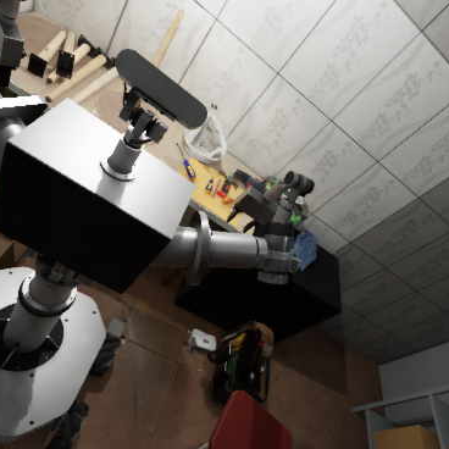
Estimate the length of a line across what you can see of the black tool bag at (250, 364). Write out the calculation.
Actual size ≈ 31.8 cm
Edges: (217, 361), (270, 366)
Size in the image = √((270 − 217)² + (366 − 361)²) = 53 px
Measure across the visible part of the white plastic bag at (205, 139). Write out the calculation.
Actual size ≈ 19.7 cm
Edges: (191, 156), (220, 123)
Size in the image = √((220 − 191)² + (156 − 123)²) = 44 px
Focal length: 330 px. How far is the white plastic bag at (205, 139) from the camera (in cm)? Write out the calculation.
Distance from the camera = focal length × actual size / size in the image = 330 × 19.7 / 44 = 147.8 cm
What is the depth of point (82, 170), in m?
0.549
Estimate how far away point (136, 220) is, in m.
0.566
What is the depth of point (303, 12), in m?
1.246
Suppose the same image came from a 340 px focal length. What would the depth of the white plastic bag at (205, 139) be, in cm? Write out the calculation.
Distance from the camera = focal length × actual size / size in the image = 340 × 19.7 / 44 = 152.2 cm
